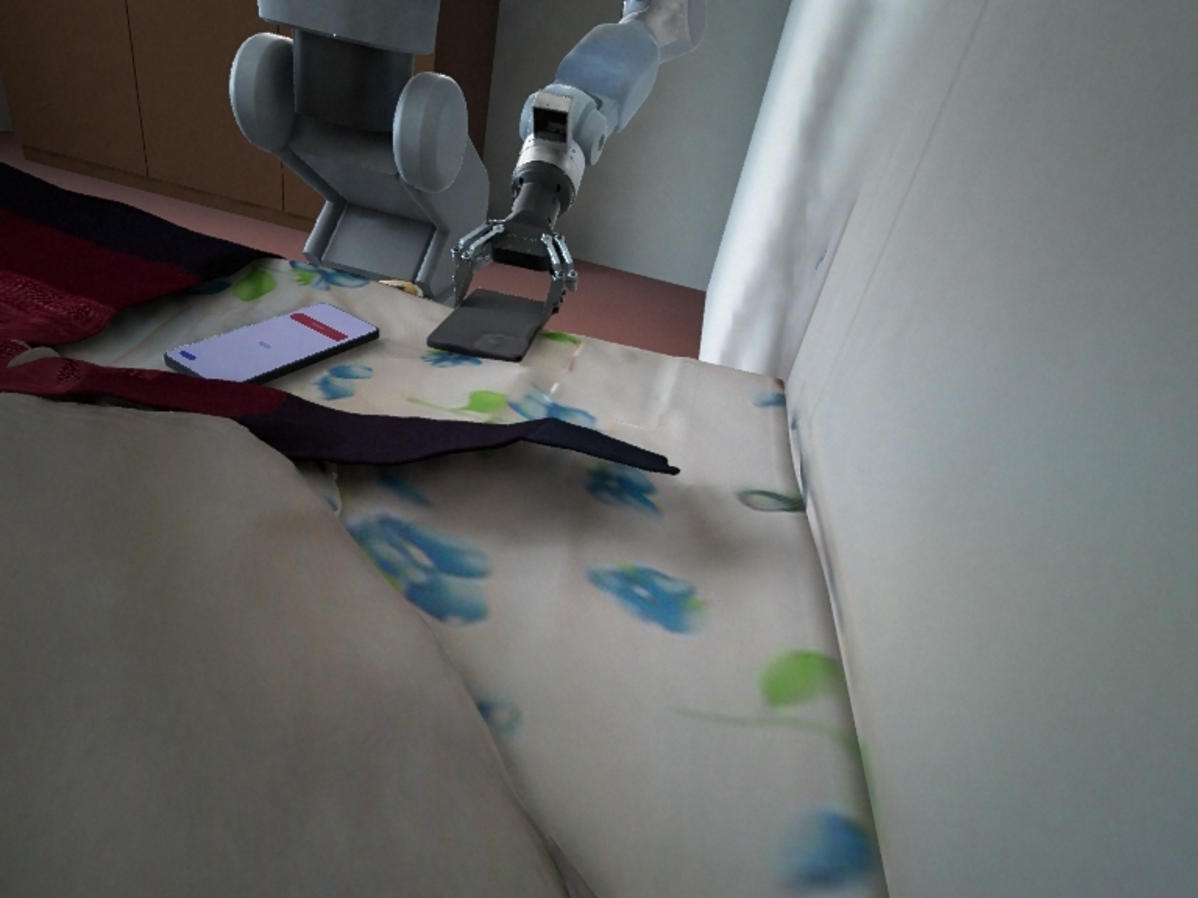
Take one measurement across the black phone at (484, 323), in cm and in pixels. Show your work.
Actual size ≈ 9.0 cm
Edge pixels: (446, 316), (538, 334)
Size in the image = √((538 − 446)² + (334 − 316)²) = 94 px
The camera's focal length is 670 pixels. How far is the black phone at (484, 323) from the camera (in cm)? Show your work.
Distance = focal length × actual size / size in the image = 670 × 9.0 / 94 = 64.1 cm
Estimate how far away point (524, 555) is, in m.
0.39
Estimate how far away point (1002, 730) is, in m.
0.20
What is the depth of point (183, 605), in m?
0.23
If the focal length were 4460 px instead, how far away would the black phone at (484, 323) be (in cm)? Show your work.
Distance = focal length × actual size / size in the image = 4460 × 9.0 / 94 = 427.0 cm
